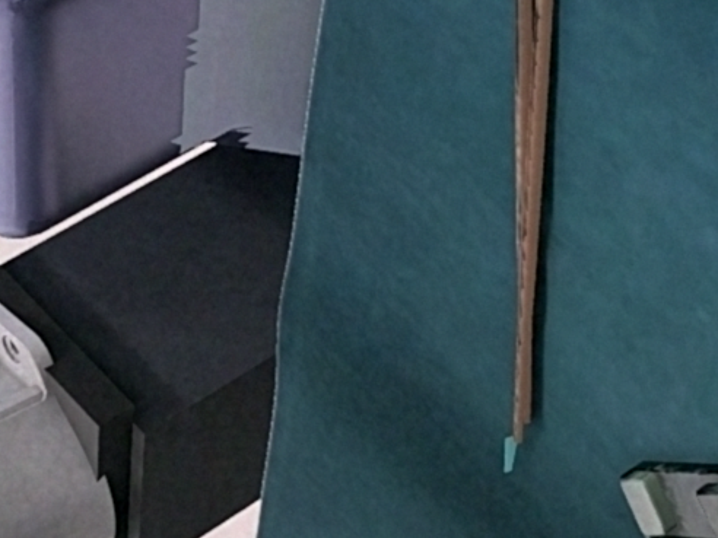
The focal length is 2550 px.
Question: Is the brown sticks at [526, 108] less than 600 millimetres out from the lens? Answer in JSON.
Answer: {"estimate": false}

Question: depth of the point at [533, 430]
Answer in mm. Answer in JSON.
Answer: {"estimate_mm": 1030}

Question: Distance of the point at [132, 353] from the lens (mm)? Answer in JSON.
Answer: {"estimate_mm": 1379}

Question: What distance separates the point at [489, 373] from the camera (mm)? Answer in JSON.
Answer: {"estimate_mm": 1036}

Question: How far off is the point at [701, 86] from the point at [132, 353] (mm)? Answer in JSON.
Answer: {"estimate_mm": 595}

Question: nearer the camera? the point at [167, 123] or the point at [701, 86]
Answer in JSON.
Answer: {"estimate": "point at [701, 86]"}

